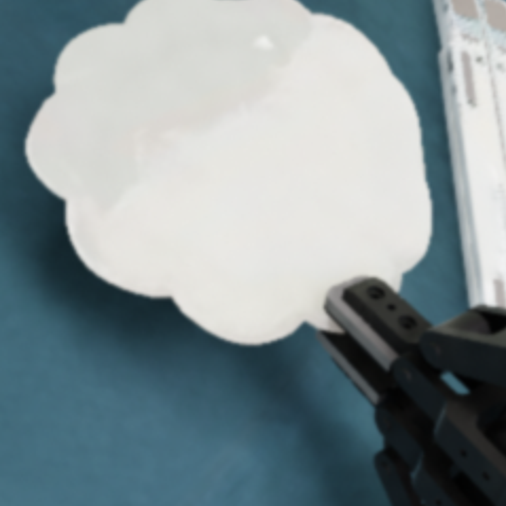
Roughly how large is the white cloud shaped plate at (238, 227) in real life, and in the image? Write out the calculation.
True size ≈ 15.7 cm
Edges: (55, 68), (425, 249)
Size in pixels = sqrt((425 - 55)^2 + (249 - 68)^2) = 412 px
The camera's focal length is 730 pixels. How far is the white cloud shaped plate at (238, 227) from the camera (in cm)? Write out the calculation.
Depth = focal length * true size / size in pixels = 730 * 15.7 / 412 = 27.8 cm
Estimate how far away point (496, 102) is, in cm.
46.8
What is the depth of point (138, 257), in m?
0.242
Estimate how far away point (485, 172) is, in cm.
43.3
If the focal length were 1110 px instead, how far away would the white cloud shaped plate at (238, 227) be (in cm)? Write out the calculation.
Depth = focal length * true size / size in pixels = 1110 * 15.7 / 412 = 42.3 cm
